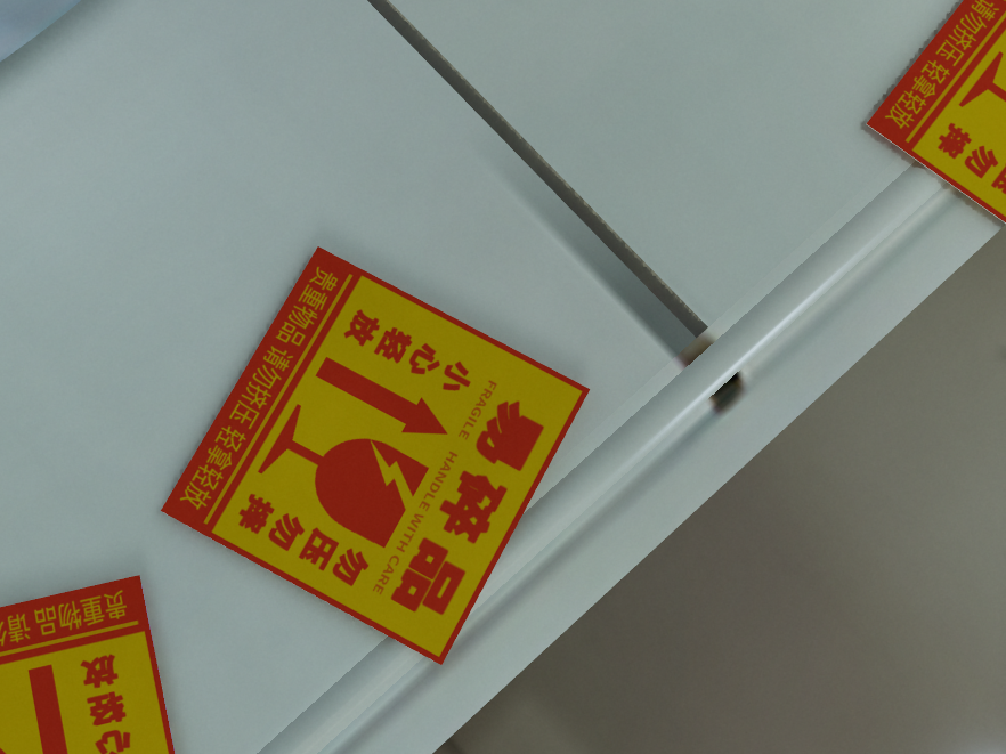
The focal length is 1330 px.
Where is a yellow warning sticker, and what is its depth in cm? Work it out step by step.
Position in the image: (331, 410)
Edge pixels: (240, 376), (515, 527)
Apparent span = sqrt((515 - 240)^2 + (527 - 376)^2) = 314 px
Physical span: about 4.9 cm
Depth = focal length * physical span / apparent span = 1330 * 4.9 / 314 = 20.8 cm
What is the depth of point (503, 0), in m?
0.22
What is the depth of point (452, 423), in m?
0.21
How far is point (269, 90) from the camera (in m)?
0.22
